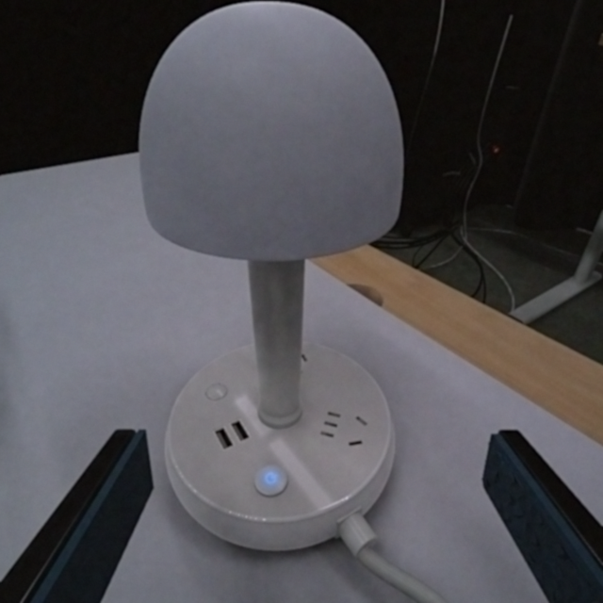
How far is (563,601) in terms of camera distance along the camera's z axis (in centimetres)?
8.1

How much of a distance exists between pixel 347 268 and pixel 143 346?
0.22 m

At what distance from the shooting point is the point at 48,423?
9.54 inches

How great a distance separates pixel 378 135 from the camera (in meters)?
0.11

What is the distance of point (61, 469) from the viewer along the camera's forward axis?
0.714ft

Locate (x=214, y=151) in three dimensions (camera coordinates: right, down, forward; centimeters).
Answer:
(-2.1, -3.7, 10.1)

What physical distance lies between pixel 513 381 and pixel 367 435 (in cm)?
15.8

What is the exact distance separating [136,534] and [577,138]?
1.98 m

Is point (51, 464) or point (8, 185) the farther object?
point (8, 185)

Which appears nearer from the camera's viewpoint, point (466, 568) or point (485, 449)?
point (466, 568)

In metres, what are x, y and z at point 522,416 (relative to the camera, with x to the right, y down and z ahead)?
(0.132, 0.069, 0.244)

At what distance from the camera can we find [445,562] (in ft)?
0.59

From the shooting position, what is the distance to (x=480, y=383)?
0.27m

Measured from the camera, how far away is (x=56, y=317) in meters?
0.33

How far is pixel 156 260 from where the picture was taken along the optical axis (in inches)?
15.94

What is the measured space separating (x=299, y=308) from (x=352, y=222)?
0.200ft

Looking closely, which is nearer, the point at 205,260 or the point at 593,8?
the point at 205,260
